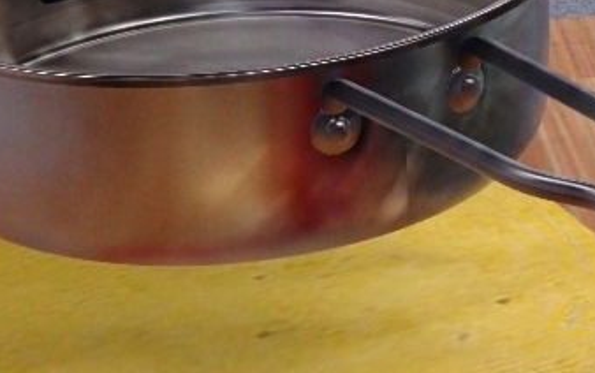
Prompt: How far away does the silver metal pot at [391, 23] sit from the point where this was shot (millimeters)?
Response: 369 millimetres

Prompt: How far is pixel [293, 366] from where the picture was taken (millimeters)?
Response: 367 millimetres

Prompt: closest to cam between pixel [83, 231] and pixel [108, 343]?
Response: pixel [83, 231]

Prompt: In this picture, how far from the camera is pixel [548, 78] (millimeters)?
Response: 282 millimetres

